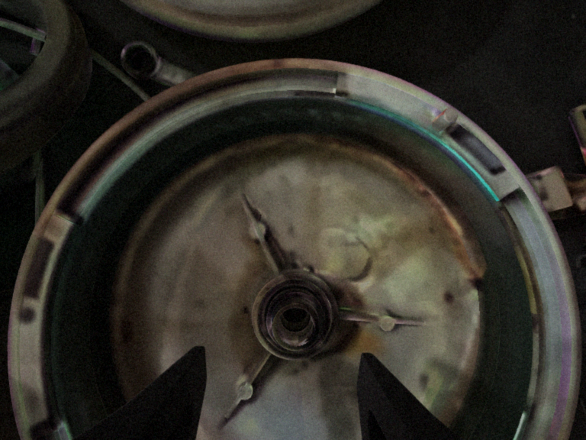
jaw tips to the steel spanner at column 164, row 76 forward along the tool axis: 11cm
L/R of the point at column 504, row 218 w.r.t. gripper: right
jaw tip to the small dark bearing at column 302, row 342 distance: 3cm
the point at column 541, row 63 depth: 18cm
